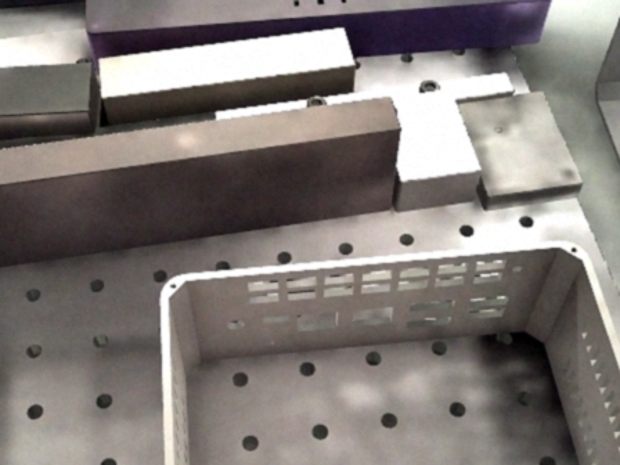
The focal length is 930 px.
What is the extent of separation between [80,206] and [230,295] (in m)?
0.076

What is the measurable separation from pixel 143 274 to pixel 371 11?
6.09 inches

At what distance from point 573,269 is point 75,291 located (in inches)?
7.33

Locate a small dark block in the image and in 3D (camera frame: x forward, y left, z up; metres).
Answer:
(4, 112), at (0.384, 0.128, 0.050)

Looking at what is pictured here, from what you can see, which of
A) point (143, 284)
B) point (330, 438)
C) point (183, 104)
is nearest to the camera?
point (330, 438)

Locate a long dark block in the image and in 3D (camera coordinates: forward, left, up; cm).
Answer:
(252, 163), at (34.2, 2.1, 2.5)

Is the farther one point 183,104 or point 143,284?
point 183,104

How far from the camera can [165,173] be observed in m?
0.337

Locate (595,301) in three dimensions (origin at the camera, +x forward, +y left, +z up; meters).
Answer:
(0.294, -0.090, -0.022)

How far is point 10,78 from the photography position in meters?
0.395

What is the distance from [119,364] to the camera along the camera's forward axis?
34.2 centimetres

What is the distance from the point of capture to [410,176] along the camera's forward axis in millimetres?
369

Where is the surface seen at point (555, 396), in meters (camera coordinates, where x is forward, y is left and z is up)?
(0.337, -0.088, -0.059)

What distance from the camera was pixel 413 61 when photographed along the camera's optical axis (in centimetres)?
43.4

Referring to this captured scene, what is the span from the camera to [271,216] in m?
0.371

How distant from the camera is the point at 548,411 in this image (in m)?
0.334

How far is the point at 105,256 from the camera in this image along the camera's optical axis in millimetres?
369

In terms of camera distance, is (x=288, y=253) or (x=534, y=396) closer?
(x=534, y=396)

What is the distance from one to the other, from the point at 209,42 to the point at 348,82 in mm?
65
